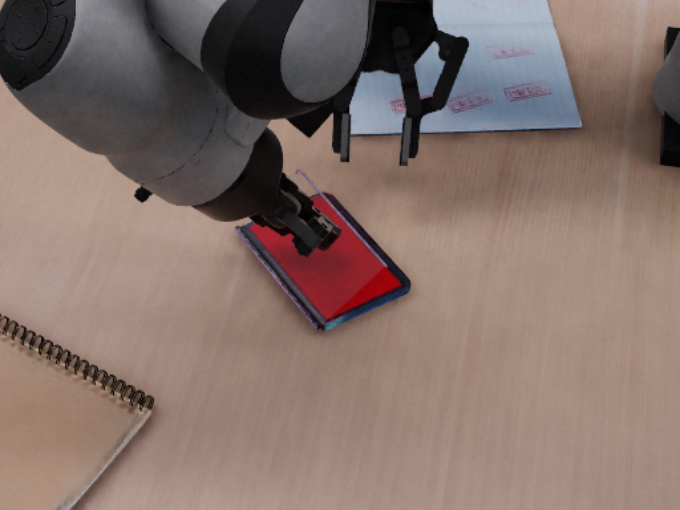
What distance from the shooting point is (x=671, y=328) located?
3.455ft

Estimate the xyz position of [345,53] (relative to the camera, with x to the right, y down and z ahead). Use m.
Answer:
(0.003, -0.113, 0.785)

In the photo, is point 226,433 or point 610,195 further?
point 610,195

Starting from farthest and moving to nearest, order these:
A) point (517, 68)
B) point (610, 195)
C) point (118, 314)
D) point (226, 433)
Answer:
point (517, 68) > point (610, 195) > point (118, 314) > point (226, 433)

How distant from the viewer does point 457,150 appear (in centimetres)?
118.8

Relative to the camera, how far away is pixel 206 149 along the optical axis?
2.884 ft

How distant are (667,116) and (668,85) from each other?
2.6cm

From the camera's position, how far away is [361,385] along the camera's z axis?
101.1 centimetres

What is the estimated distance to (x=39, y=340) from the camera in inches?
40.81

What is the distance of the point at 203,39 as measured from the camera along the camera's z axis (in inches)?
30.78

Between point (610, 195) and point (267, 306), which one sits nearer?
point (267, 306)

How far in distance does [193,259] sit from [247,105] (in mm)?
324

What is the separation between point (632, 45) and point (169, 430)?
588 millimetres

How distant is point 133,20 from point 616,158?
20.20 inches

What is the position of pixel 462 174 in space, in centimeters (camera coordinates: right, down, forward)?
(10.2, -6.7, 116.8)

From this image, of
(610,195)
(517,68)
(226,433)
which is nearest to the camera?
(226,433)

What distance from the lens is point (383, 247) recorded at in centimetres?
110.8

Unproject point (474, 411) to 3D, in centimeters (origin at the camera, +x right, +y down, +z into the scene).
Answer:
(9.6, 11.1, 99.7)

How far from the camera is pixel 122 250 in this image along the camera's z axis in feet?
3.62

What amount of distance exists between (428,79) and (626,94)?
0.574ft

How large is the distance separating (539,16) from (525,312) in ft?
1.22

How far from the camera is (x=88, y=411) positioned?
983mm

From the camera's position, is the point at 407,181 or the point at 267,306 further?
the point at 407,181
